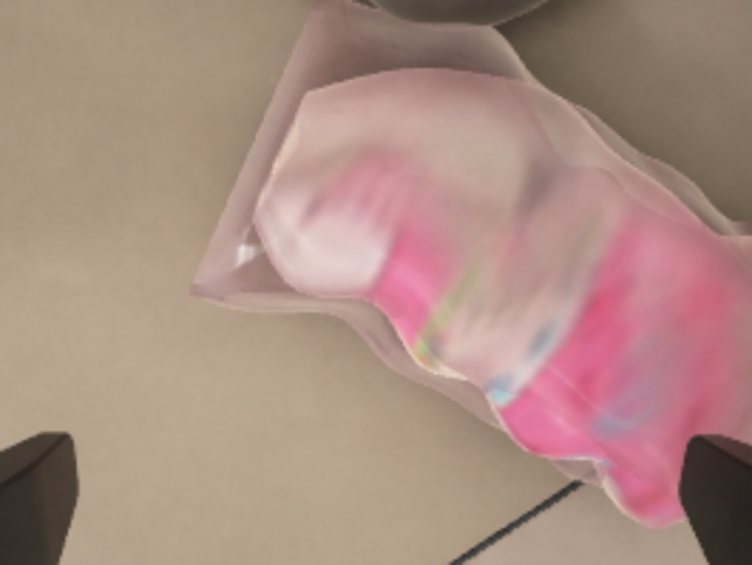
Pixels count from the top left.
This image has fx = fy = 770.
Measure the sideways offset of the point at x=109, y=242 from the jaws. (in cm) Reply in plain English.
5.7 centimetres left.
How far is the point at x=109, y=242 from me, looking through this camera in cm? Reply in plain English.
That's 18.1 centimetres.
